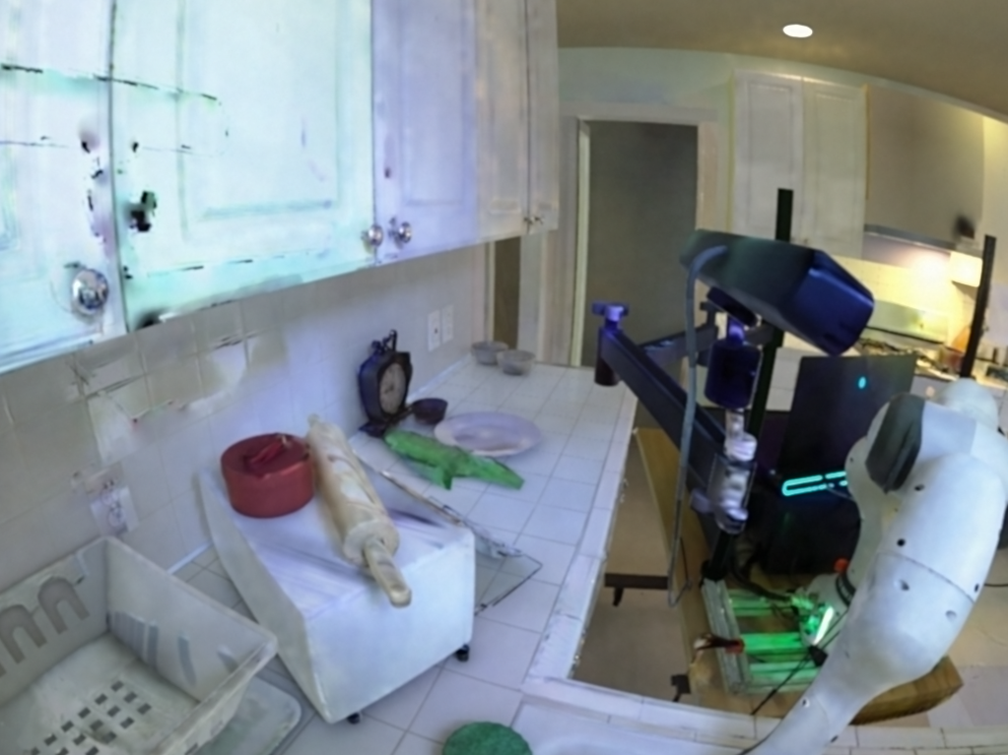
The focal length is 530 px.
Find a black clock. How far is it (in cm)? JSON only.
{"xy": [390, 388], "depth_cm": 127.7}
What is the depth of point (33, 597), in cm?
52.7
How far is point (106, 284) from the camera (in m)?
0.31
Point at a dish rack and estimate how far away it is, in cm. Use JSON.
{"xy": [177, 662], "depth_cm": 54.7}
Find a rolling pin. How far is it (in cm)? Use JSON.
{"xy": [373, 525], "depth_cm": 51.1}
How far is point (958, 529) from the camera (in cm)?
23.7
